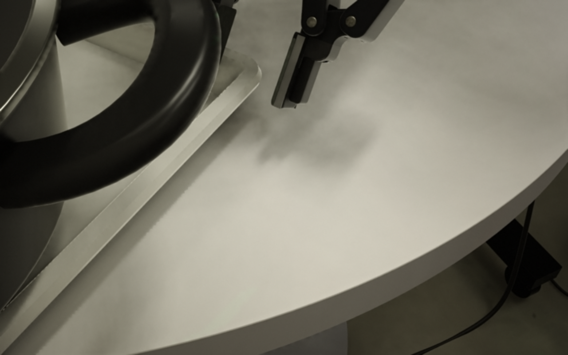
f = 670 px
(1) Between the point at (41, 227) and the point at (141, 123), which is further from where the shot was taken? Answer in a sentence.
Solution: In this photo, of the point at (141, 123) and the point at (41, 227), the more distant one is the point at (41, 227).
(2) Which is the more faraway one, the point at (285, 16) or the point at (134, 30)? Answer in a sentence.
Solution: Checking the point at (285, 16) against the point at (134, 30), the farther from the camera turns out to be the point at (285, 16).
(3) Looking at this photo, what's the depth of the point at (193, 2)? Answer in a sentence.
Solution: The camera is separated from the point at (193, 2) by 22.6cm.
